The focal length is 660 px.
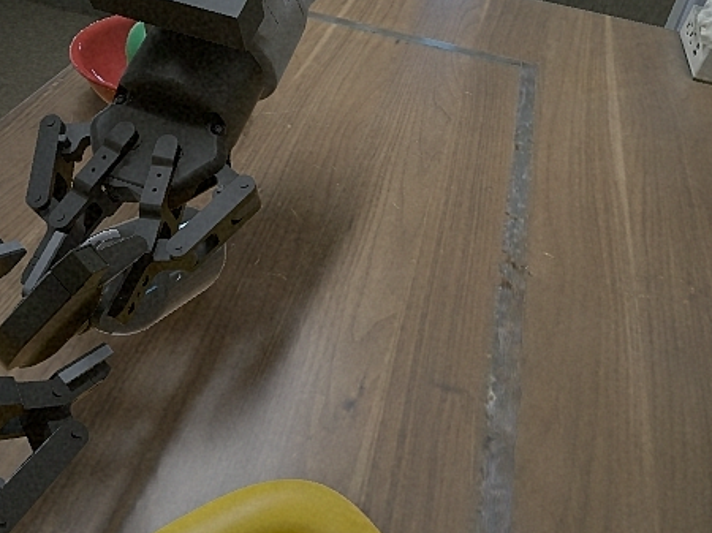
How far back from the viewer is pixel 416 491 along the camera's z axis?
39.2cm

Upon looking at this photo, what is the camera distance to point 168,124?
37.0cm

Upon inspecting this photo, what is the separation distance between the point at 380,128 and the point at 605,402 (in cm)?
33.4

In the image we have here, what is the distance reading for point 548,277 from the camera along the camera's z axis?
1.746 feet

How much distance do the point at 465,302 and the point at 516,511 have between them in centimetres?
15.8

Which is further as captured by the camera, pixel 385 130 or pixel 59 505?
pixel 385 130

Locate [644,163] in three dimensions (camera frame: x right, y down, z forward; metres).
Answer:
(0.292, -0.105, 0.668)

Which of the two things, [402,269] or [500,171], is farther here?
[500,171]

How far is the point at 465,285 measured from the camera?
1.687 ft

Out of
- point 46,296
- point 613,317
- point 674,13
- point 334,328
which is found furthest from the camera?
point 674,13

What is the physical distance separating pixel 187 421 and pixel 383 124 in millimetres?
370

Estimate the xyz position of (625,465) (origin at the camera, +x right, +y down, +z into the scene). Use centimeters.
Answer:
(16.7, 12.3, 42.2)

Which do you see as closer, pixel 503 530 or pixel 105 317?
pixel 105 317

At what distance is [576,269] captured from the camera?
543mm

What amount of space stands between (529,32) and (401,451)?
0.65m

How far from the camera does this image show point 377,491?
0.39 metres

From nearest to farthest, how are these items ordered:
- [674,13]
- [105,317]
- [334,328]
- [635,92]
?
[105,317]
[334,328]
[635,92]
[674,13]

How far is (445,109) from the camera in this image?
2.274 ft

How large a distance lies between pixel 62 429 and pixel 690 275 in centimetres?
49.2

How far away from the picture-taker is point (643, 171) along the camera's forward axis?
2.156 ft

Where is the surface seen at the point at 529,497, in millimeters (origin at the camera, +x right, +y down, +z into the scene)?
(101, 134, 399)

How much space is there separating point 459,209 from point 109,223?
0.949 feet

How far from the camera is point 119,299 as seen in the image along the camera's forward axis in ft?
1.11
